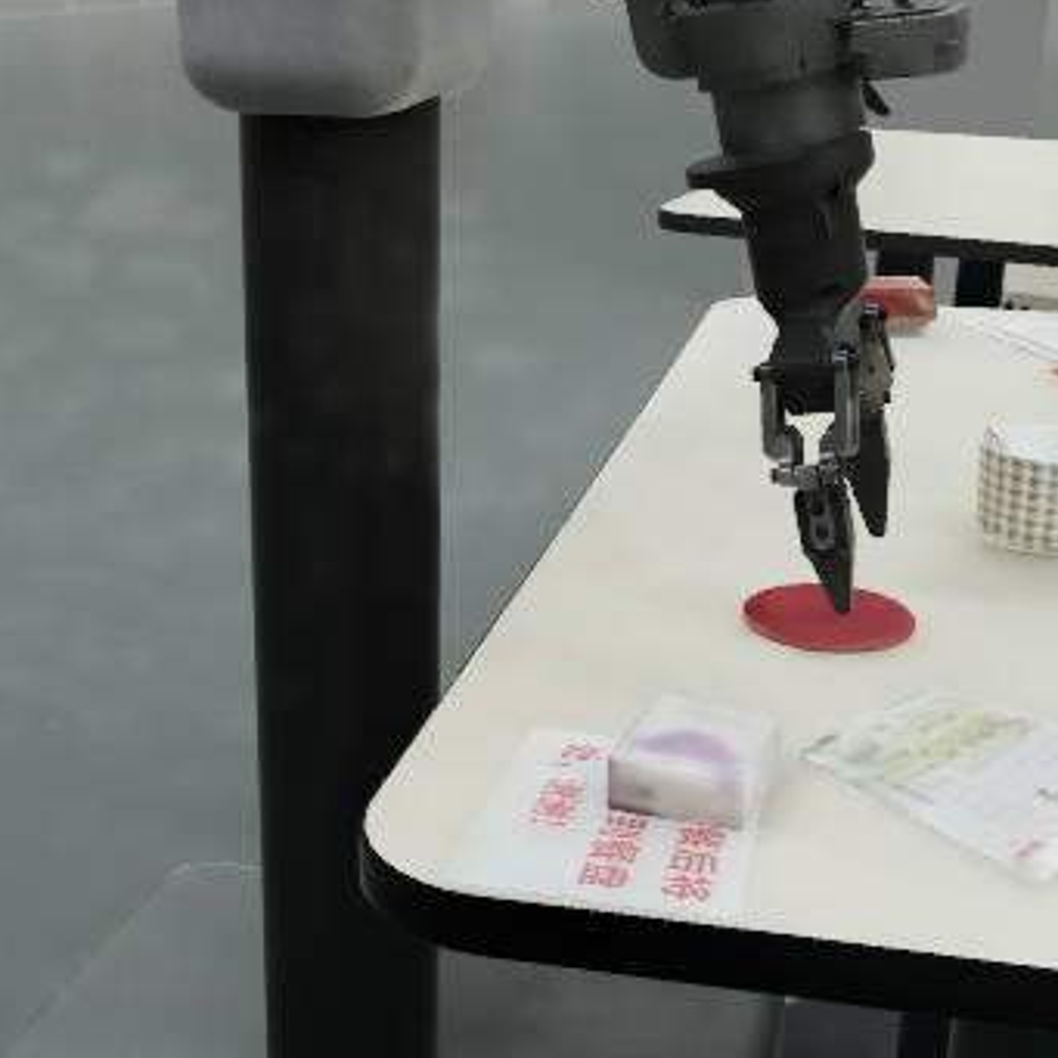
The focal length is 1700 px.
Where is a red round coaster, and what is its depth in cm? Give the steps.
Position in the image: (870, 628)
Endpoints: (741, 611), (914, 627)
Span in the image = sqrt((914 - 741)**2 + (627 - 611)**2) = 174 px
Physical span ~ 8.9 cm
Depth = focal length * physical span / span in the image = 1700 * 8.9 / 174 = 87.0 cm
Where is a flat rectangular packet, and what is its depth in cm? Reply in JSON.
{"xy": [969, 749], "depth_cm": 73.8}
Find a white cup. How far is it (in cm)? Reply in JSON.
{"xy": [1047, 513], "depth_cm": 97.6}
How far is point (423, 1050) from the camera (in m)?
1.245
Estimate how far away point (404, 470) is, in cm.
110.5
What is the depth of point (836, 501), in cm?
70.2
